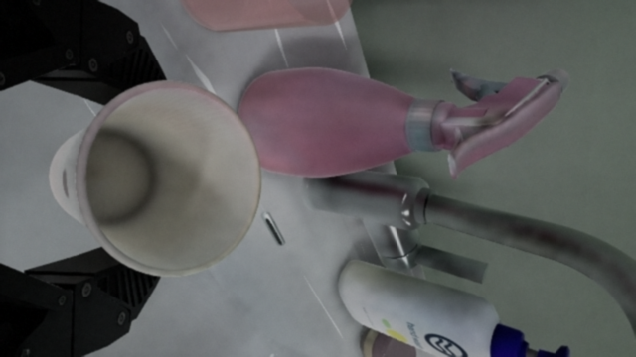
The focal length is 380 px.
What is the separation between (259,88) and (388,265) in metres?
0.20

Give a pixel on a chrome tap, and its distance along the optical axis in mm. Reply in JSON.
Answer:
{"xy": [359, 196], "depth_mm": 315}

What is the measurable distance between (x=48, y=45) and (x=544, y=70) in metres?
0.39

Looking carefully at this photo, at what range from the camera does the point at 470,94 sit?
9.53 inches

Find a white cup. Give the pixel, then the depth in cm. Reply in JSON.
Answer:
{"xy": [128, 171], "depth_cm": 20.6}

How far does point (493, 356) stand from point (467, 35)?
0.992 ft

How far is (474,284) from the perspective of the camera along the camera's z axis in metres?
0.58

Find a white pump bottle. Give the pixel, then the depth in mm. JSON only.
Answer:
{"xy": [464, 321], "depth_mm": 322}

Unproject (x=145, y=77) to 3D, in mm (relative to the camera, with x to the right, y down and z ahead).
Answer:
(-72, -42, 158)

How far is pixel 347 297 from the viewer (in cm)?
40.4

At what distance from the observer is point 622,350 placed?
493 millimetres

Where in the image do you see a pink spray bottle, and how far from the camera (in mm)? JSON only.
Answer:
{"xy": [283, 132], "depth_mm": 253}

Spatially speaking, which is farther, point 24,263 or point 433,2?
point 433,2

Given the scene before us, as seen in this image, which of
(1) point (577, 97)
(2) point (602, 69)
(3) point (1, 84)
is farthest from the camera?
(1) point (577, 97)

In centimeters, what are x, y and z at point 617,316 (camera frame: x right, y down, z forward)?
(37.0, 17.1, 46.7)

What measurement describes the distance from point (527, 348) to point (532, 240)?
5.74 inches

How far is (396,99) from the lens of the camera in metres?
0.23

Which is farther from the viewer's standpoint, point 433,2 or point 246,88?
point 433,2

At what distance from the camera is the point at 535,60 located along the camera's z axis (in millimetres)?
356

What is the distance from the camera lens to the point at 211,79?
0.897 ft

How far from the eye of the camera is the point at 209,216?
0.18m
